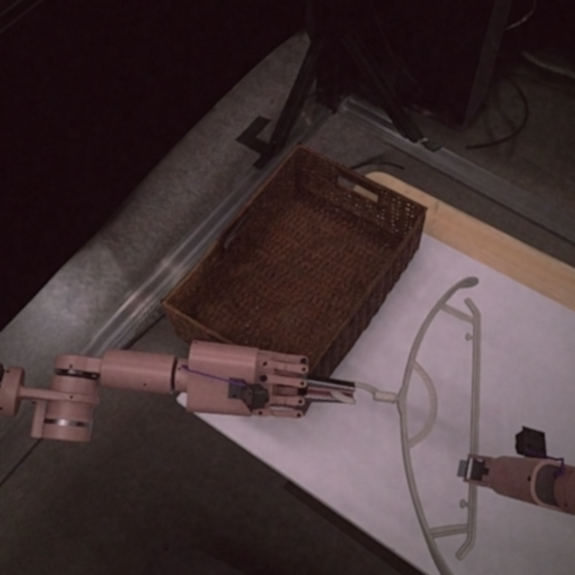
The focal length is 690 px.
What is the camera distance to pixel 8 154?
1624 millimetres

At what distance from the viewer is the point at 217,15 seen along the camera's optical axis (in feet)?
6.787

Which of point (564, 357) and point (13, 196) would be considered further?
point (13, 196)

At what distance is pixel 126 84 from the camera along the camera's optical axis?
1860 mm

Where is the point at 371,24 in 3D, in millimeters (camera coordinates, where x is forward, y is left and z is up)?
(2005, -244, 764)

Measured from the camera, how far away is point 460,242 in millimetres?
1253

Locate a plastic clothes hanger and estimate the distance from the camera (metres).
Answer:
(415, 499), 0.786 metres

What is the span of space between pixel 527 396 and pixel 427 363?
16.3 cm

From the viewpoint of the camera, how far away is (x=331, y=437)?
106.8cm

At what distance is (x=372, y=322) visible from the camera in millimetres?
1163

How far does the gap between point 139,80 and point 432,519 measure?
142.0 cm

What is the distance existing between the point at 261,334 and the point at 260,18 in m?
1.449

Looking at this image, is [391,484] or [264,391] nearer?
[264,391]

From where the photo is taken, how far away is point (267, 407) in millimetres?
849

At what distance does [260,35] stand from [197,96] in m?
0.325

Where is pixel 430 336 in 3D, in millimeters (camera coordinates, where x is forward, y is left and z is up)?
(1145, -238, -81)

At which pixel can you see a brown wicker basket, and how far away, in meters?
(309,271), 1.205 meters

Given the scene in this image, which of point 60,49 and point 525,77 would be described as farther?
point 525,77

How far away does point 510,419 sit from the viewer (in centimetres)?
107.1
